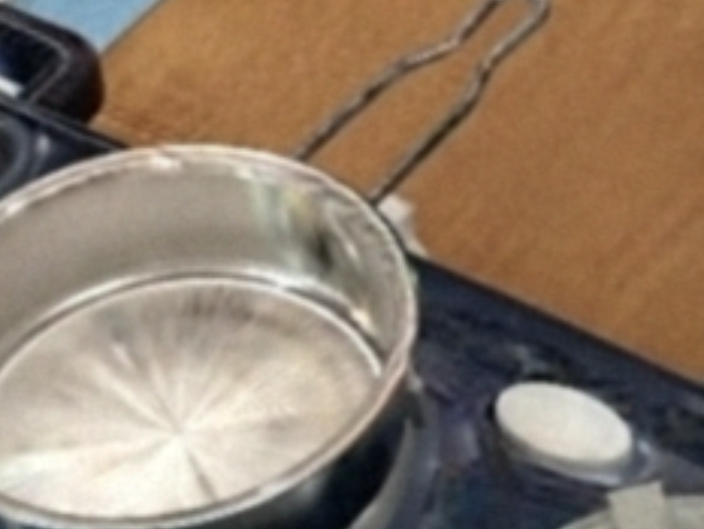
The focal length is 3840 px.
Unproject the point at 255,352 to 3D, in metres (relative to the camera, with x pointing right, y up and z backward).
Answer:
(-0.019, -0.017, -0.744)

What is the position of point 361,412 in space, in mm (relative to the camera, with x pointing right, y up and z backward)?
(2, -27, -689)

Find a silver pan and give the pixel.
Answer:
[249,394]

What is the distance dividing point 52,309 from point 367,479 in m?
0.087

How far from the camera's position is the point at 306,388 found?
73.5 centimetres

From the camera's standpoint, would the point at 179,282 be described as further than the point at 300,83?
No

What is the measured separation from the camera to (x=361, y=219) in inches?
28.51

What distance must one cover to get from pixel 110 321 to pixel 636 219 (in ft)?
0.438

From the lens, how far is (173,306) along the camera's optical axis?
755 mm

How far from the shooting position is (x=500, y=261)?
2.709ft

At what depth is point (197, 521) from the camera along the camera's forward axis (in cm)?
67.5

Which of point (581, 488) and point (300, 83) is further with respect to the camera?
point (300, 83)

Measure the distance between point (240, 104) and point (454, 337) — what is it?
0.133 m

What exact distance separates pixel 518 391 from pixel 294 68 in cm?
16.0

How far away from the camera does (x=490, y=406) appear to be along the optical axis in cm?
74.1

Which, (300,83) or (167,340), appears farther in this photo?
(300,83)

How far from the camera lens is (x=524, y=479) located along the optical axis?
0.729 m

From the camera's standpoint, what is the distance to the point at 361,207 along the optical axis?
0.726 meters
